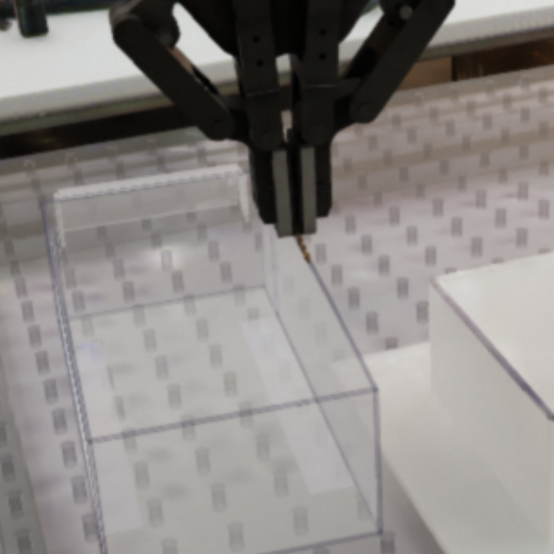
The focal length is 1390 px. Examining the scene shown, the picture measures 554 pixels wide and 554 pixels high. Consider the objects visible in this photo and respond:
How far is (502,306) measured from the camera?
570 mm

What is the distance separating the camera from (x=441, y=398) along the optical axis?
568mm

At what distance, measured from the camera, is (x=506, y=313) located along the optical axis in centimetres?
57.2

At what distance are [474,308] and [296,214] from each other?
8.7 centimetres

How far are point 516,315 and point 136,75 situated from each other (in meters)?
0.61

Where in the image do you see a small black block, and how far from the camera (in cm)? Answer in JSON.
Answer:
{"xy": [26, 18], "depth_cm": 120.5}

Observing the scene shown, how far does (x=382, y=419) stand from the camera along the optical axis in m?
0.56

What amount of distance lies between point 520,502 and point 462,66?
1361 mm

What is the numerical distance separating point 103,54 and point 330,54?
700 millimetres

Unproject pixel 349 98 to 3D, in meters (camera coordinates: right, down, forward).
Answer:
(0.027, -0.066, 0.512)

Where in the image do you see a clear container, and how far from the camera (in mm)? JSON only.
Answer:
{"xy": [205, 381], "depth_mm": 598}

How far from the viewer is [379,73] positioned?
506 mm

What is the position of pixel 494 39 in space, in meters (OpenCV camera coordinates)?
(0.197, -0.215, 1.253)

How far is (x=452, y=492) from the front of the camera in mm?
519

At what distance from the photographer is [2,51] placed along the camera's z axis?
119.0 cm

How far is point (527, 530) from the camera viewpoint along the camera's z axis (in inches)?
19.58
